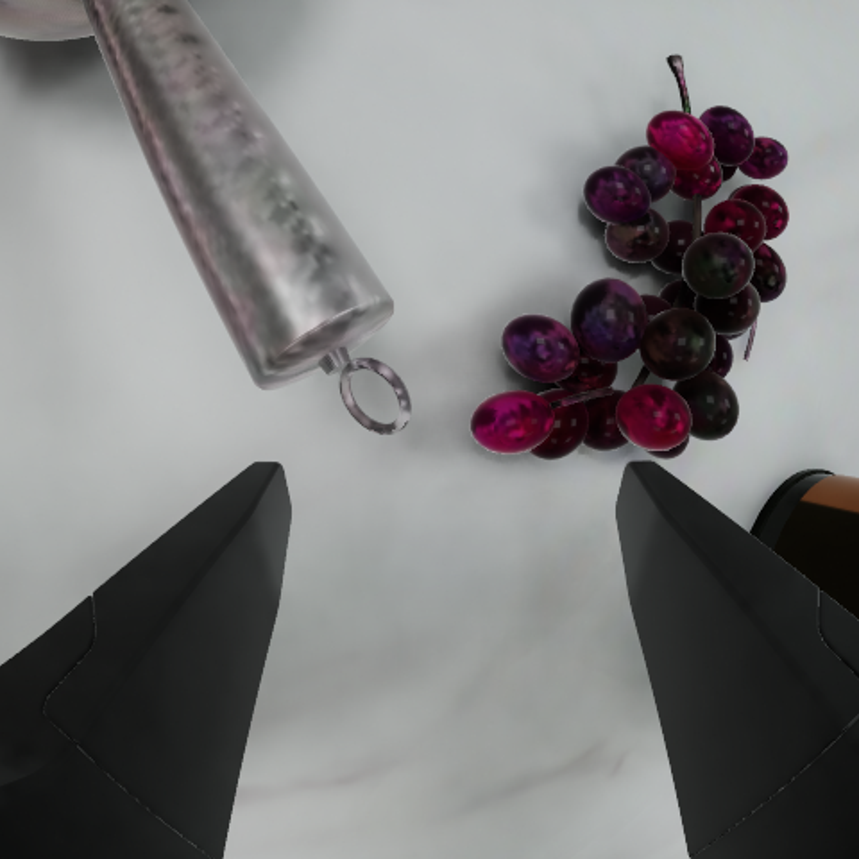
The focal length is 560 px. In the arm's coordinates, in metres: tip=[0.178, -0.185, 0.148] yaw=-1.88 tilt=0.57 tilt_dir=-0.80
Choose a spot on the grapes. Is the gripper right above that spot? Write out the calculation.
Grapes: at (612, 419)
Going straight down, the gripper lands at: (373, 441)
Error right in the picture ~ 0.061 m
Error up in the picture ~ 0.007 m
Picture right, in the arm's axes = (cos(yaw), sin(yaw)) = (cos(-1.88), sin(-1.88)) = (-0.304, -0.953)
Picture up, in the arm's axes = (-sin(yaw), cos(yaw)) = (0.953, -0.304)
Move = error right * picture right + error up * picture up = 0.061 * (-0.304, -0.953) + 0.007 * (0.953, -0.304) = (-0.012, -0.060) m
New position = tip + move = (0.178, -0.185) + (-0.012, -0.060) = (0.166, -0.245) m
Length of the move = sqrt((-0.012)**2 + (-0.060)**2) = 0.061 m
Lined up (within 0.02 m)? 0.061 >= 0.02, so no
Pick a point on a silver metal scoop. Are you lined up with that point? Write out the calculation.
Silver metal scoop: at (219, 149)
Going straight down, the gripper lands at: (373, 441)
Error right in the picture ~ -0.035 m
Error up in the picture ~ 0.047 m
Picture right, in the arm's axes = (cos(yaw), sin(yaw)) = (cos(-1.88), sin(-1.88)) = (-0.304, -0.953)
Picture up, in the arm's axes = (-sin(yaw), cos(yaw)) = (0.953, -0.304)
Move = error right * picture right + error up * picture up = -0.035 * (-0.304, -0.953) + 0.047 * (0.953, -0.304) = (0.055, 0.019) m
New position = tip + move = (0.178, -0.185) + (0.055, 0.019) = (0.233, -0.166) m
Length of the move = sqrt(0.055**2 + 0.019**2) = 0.058 m
Lined up (within 0.02 m)? 0.058 >= 0.02, so no
